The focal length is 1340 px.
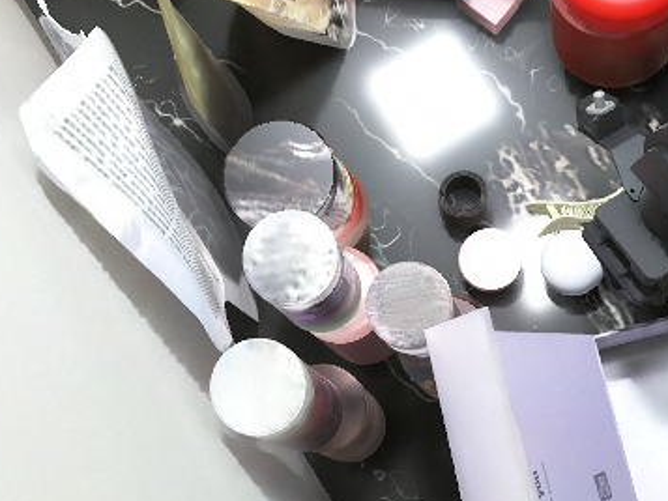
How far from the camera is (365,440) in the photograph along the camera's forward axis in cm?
100.7

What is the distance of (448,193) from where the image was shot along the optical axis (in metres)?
1.125

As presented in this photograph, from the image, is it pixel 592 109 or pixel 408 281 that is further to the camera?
pixel 592 109

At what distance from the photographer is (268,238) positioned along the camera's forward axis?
2.774 feet

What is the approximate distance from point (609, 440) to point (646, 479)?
0.081 metres

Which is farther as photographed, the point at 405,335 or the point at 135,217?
the point at 405,335

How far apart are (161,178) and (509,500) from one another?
0.966 ft

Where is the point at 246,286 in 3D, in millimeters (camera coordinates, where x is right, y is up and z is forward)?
(-73, -30, 1106)

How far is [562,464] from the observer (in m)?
0.937

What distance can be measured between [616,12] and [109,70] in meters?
0.382

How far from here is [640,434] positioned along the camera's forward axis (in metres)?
1.070

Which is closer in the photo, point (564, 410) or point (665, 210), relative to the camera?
point (665, 210)

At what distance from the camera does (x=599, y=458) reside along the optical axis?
0.983 meters

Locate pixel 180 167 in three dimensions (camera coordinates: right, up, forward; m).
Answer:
(-0.118, 0.064, 1.029)

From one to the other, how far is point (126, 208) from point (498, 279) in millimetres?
395

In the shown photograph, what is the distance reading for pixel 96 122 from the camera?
807 millimetres

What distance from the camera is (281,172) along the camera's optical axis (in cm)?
92.3
